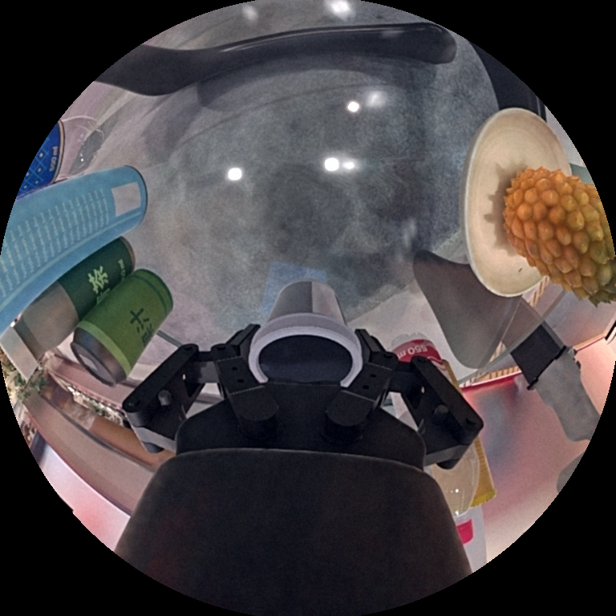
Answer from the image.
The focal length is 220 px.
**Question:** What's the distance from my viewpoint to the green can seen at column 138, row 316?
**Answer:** Its depth is about 14.7 cm.

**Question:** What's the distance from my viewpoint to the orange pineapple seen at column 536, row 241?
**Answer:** Its depth is about 9.2 cm.

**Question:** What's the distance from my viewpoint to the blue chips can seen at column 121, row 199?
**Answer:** Its depth is about 10.9 cm.

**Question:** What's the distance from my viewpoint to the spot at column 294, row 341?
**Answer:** Its depth is about 11.7 cm.

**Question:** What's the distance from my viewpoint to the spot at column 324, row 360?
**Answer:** Its depth is about 12.6 cm.

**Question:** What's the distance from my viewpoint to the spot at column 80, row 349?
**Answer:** Its depth is about 10.4 cm.

